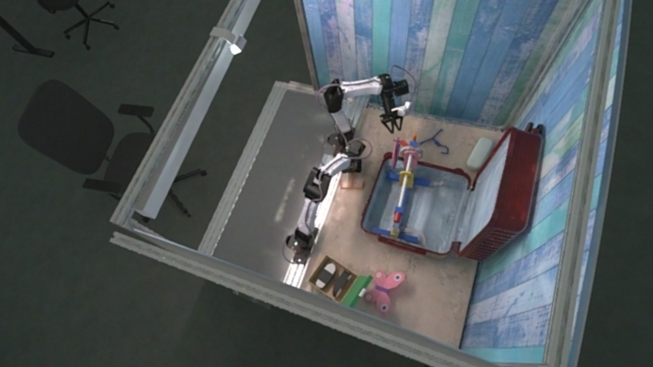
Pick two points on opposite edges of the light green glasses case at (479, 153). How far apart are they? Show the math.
Real span ≈ 17.9 cm
Opposite edges: (471, 168), (488, 138)
Apparent span = √((488 - 471)² + (168 - 138)²) = 34 px
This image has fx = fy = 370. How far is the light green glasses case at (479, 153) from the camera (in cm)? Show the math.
Distance = focal length · real span / apparent span = 370 · 17.9 / 34 = 194.8 cm
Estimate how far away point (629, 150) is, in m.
2.435
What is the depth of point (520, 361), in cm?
92.9
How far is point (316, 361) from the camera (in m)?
2.348
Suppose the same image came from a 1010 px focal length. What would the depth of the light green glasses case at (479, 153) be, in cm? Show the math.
Distance = focal length · real span / apparent span = 1010 · 17.9 / 34 = 531.7 cm
